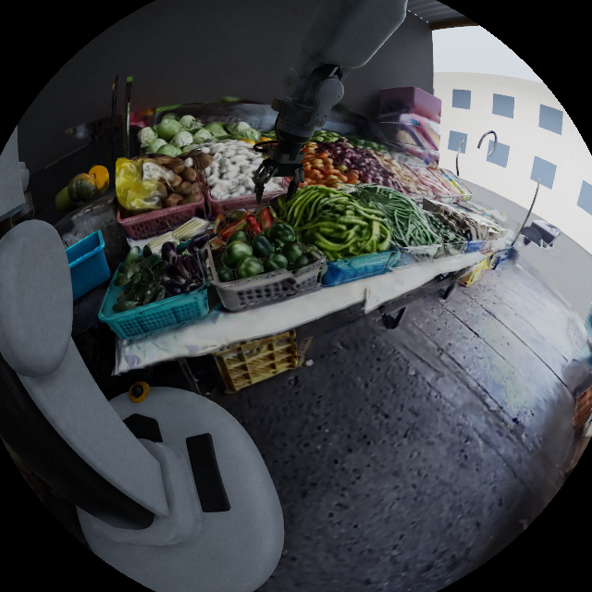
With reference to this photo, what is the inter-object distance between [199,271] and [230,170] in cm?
49.7

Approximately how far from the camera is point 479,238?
97.5cm

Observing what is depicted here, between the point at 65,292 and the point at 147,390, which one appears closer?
the point at 65,292

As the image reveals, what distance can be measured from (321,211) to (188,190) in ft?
1.495

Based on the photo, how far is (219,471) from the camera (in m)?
0.340

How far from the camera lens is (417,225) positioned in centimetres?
68.1

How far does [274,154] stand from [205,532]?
749 mm

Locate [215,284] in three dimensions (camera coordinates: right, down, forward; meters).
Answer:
(-0.172, -0.025, 0.458)

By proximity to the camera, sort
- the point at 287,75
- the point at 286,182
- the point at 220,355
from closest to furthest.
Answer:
the point at 287,75 < the point at 220,355 < the point at 286,182

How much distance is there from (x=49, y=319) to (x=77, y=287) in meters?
0.492

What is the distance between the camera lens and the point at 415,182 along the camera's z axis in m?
1.139

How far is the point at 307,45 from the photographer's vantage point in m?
0.181

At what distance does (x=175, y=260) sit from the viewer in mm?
494

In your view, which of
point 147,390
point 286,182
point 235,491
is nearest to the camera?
point 235,491

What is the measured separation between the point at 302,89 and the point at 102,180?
3.030 feet

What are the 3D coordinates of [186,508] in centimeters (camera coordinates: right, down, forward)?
(-19.7, 38.2, 24.2)

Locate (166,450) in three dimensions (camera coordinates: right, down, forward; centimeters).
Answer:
(-25.4, 30.5, 31.9)

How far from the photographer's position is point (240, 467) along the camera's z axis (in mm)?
358

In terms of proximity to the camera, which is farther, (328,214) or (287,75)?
(328,214)

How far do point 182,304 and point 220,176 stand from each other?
548 mm

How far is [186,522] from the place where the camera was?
0.216 meters

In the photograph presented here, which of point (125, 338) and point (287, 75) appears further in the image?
point (125, 338)

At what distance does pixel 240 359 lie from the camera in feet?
2.176
